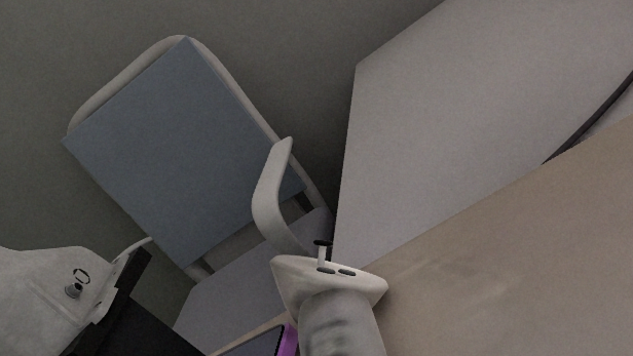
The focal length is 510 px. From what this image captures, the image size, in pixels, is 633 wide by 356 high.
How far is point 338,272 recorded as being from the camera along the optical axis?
299mm

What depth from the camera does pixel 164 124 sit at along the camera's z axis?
4.431ft

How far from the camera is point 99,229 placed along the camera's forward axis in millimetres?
1593

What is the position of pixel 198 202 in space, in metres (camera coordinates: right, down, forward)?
(-0.301, 0.068, 1.408)

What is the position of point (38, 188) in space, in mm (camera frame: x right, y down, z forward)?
(-749, 34, 1546)

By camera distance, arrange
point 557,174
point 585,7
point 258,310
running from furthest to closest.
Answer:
point 258,310 > point 585,7 > point 557,174

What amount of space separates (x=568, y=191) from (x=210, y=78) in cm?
110.2

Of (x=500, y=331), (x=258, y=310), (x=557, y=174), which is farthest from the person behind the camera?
(x=258, y=310)

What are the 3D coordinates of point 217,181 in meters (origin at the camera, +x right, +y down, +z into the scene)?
(-0.247, 0.011, 1.376)

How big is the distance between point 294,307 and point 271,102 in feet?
3.618

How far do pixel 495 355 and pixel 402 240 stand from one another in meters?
0.296

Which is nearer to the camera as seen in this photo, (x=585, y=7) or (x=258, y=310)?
(x=585, y=7)

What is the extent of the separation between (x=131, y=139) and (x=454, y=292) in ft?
4.099

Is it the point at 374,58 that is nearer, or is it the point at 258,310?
the point at 258,310

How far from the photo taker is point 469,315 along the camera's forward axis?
237 millimetres

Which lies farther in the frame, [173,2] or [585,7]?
[173,2]

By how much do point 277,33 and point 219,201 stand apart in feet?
1.486

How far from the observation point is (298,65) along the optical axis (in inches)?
51.21

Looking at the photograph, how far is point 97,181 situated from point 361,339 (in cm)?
133.0

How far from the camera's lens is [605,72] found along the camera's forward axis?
486 mm

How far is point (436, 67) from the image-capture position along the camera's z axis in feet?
2.803

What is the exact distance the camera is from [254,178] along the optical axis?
134.5cm

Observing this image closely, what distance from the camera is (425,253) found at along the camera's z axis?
302mm
